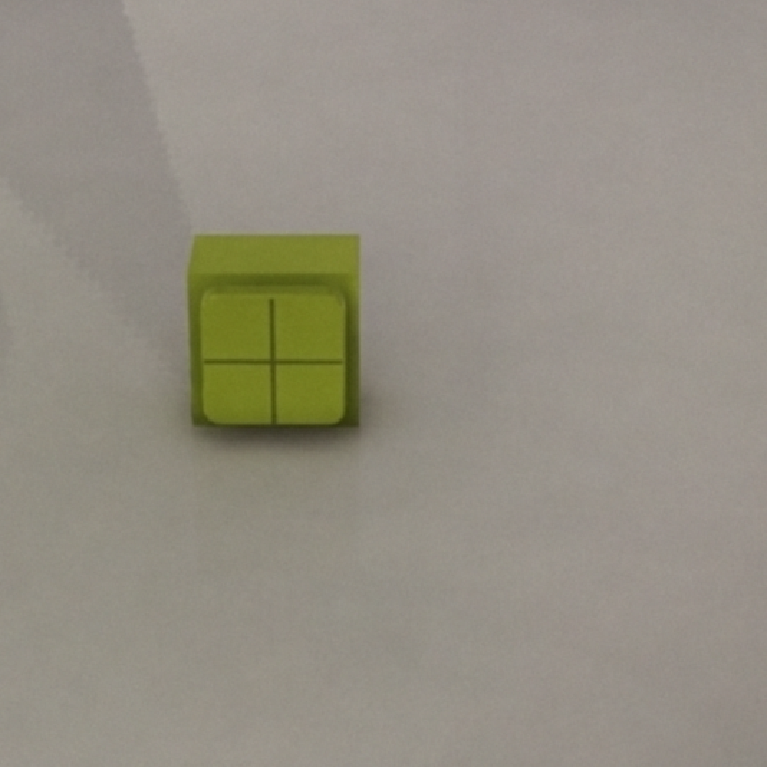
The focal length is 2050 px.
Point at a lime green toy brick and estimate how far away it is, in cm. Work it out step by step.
Position in the image: (269, 359)
Edges: (273, 234), (273, 426)
Size in pixels = 426 - 234 = 192 px
Physical size ≈ 3.7 cm
Distance = focal length × physical size / size in pixels = 2050 × 3.7 / 192 = 39.5 cm
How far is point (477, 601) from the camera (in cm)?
33.3
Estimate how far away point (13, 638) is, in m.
0.33
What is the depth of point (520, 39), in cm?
61.9
